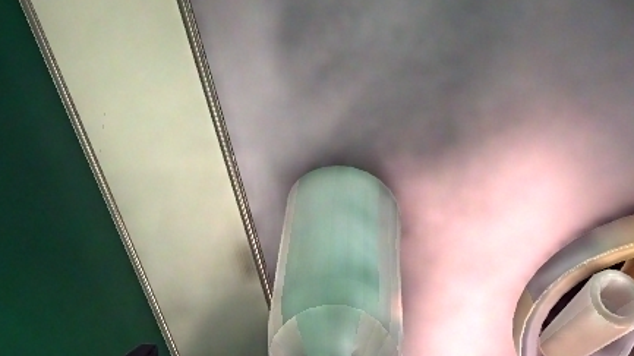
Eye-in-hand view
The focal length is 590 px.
The bottle located at 336,258 further away than the short white hollow cylinder located at 605,295?
[1] No [2] Yes
Answer: [1] No
need distance the bottle located at 336,258 to the short white hollow cylinder located at 605,295
[1] 200 millimeters [2] 88 millimeters [3] 58 millimeters [4] 132 millimeters
Answer: [2] 88 millimeters
Find the distance between the spot at 318,30 and the camera.
[1] 258 millimeters [2] 144 millimeters
Answer: [2] 144 millimeters
How much deeper does the spot at 620,346 sit in the image than the spot at 368,78?
[1] 30 millimeters [2] 51 millimeters [3] 18 millimeters
Answer: [1] 30 millimeters
Depth reading at the spot at 584,355?
[1] 35 millimeters [2] 77 millimeters [3] 169 millimeters
Answer: [3] 169 millimeters
